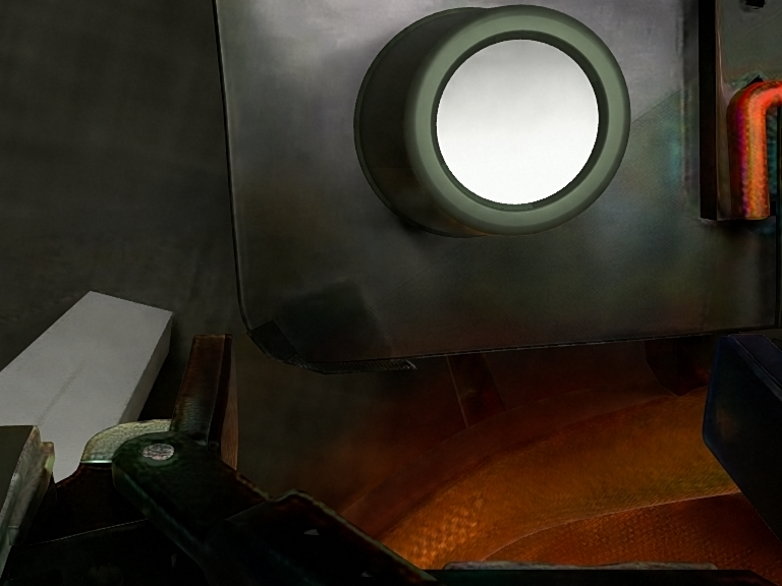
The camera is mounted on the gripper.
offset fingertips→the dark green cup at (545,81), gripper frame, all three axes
Right by 27 mm, up by 42 mm and forward by 60 mm.
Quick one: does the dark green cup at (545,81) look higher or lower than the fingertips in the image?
Higher.
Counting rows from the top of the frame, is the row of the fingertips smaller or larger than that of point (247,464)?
Smaller.
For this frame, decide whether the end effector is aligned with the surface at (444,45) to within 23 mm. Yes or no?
No.
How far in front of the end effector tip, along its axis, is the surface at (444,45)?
60 mm.
